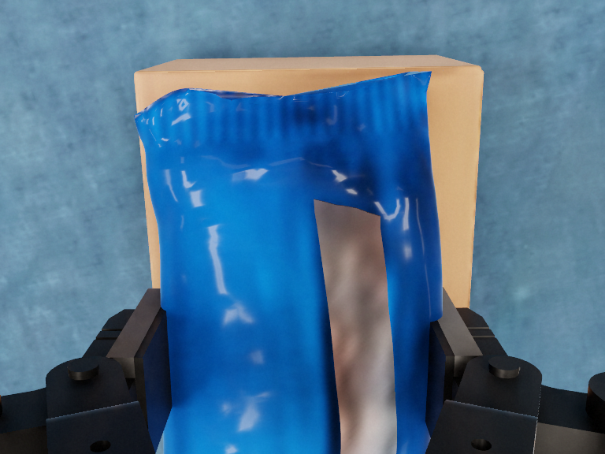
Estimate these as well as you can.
(1) From the camera's viewpoint, is point column 562, row 42 closer in than point column 378, row 417? (yes/no)
Solution: No
(2) Is it the case that point column 336, row 440 lies farther from the camera than point column 134, row 450? (yes/no)
Solution: Yes
(3) Estimate depth: point column 402, row 283.
Solution: Roughly 12.8 cm
(4) dist point column 378, row 417 to point column 216, row 200?
Solution: Roughly 5.3 cm
